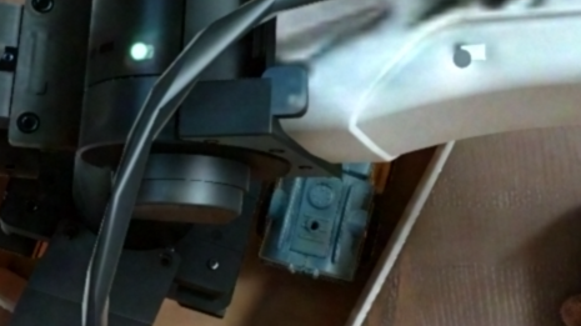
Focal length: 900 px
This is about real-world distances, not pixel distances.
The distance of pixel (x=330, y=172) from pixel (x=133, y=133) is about 94 mm.
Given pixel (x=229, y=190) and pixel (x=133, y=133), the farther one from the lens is pixel (x=229, y=190).
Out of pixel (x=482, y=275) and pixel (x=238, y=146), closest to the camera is pixel (x=238, y=146).
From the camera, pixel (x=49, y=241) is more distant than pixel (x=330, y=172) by 118 mm.
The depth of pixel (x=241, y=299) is 492 mm.
